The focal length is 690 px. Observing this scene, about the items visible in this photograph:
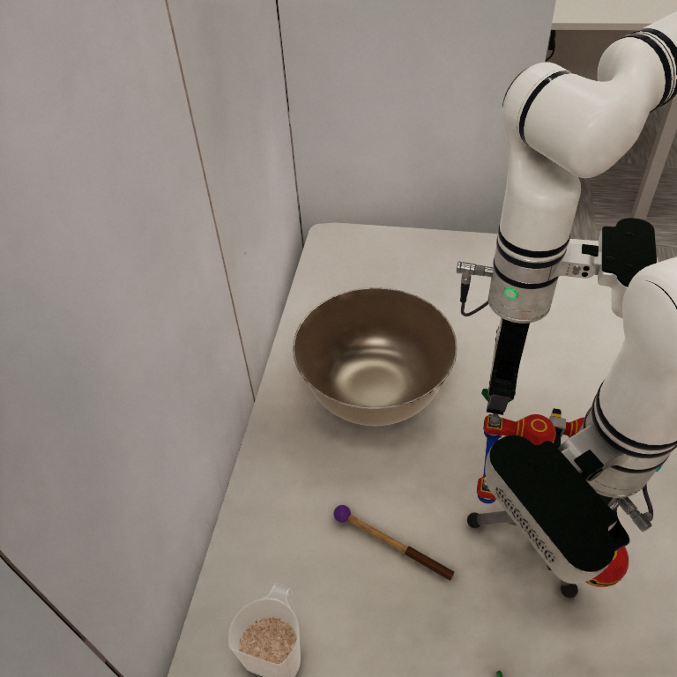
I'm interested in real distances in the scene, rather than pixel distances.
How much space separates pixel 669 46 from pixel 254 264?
1.895 feet

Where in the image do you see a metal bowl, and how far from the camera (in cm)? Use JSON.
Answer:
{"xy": [383, 381], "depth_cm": 100.4}

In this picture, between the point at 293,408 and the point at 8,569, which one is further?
the point at 293,408

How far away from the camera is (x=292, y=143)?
1137 mm

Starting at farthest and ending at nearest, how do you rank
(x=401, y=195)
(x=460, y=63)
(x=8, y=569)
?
(x=401, y=195), (x=460, y=63), (x=8, y=569)

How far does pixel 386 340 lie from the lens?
1038 millimetres

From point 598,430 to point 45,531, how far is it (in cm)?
39.0

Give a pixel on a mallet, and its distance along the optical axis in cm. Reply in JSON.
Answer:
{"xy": [440, 569], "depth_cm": 79.6}

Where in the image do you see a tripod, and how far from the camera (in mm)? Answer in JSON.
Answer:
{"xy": [476, 521], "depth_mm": 828}

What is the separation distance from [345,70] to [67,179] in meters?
0.682

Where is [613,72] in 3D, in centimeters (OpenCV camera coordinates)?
(20.1, -19.4, 50.4)

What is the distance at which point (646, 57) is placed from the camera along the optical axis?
1.598 feet

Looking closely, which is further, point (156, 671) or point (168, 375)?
point (156, 671)

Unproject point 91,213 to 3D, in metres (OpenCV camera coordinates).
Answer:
(-0.181, -0.091, 0.505)

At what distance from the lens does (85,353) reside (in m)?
0.521

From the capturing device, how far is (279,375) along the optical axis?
102.3cm

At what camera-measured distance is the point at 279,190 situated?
107.2cm

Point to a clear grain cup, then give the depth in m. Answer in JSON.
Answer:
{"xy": [257, 666], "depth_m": 0.702}

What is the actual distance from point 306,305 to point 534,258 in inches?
23.60

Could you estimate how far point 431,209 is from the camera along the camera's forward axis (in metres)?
1.257

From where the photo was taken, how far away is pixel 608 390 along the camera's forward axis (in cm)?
42.4
